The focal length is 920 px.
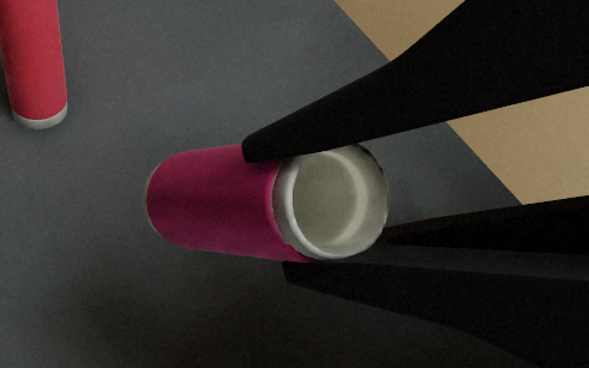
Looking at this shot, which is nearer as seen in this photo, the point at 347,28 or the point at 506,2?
the point at 506,2

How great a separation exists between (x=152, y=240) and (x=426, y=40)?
0.562 feet

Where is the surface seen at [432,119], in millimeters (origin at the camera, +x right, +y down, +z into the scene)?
(15, -7, 100)

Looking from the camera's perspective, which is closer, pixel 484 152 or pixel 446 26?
pixel 446 26

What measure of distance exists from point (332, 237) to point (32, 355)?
4.99 inches

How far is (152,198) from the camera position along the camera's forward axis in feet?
0.539

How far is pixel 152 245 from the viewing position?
257 millimetres

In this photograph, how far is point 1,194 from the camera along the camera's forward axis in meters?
0.261

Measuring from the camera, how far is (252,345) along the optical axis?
0.792 feet

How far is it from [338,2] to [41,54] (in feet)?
4.067

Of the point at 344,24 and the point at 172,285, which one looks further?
the point at 344,24

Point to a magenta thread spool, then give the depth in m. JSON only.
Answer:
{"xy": [232, 198], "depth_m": 0.135}

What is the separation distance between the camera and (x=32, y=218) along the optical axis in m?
0.257

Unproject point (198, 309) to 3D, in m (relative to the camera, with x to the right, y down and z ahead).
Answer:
(-0.026, 0.034, 0.246)

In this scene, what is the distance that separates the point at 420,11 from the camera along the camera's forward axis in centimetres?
147.0

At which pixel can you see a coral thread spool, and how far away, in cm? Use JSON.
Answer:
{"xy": [26, 30], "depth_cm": 24.5}

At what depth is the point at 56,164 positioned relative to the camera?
0.886 ft

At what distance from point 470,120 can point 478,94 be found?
4.154 feet

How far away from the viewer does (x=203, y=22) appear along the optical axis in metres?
0.316
